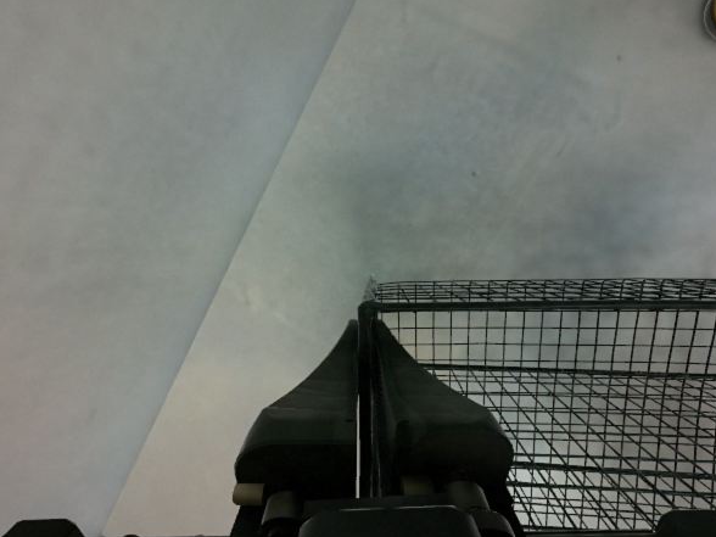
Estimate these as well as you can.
[INFO] the black wire rack at (368, 463) compared to the spot at (449, 185), nearer: black wire rack at (368, 463)
[INFO] the spot at (141, 175) depth value (m): 0.145
[INFO] depth order the spot at (459, 314) vs the spot at (17, 182) - farther: spot at (459, 314)
[INFO] the spot at (225, 3) camera range (m): 0.139
[INFO] the black wire rack at (368, 463) ↔ the spot at (449, 185) distance (m): 0.237
